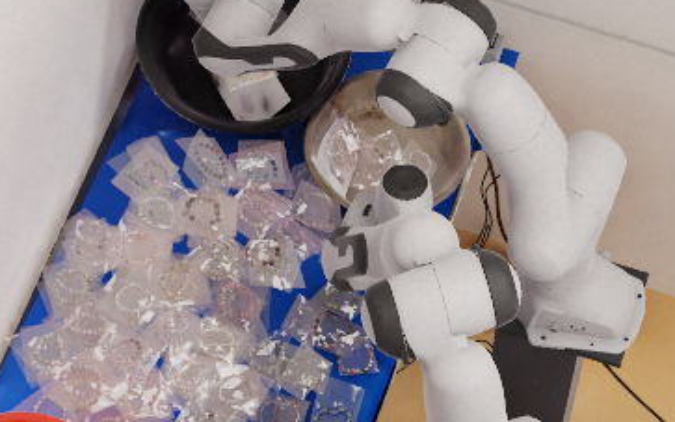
Input: Give me the depth of the bagged pink bead bracelet at pixel [224, 302]. Roughly is fine.
Output: Around 14 ft.
Input: Give me the depth of the point at [456, 56]. Roughly is fine.
Output: Around 13 ft.
Input: Give me the depth of the point at [480, 370]. Roughly is fine.
Output: Around 12 ft.
Input: Give me the depth of the point at [506, 328]. Roughly is fine.
Output: Around 14 ft.
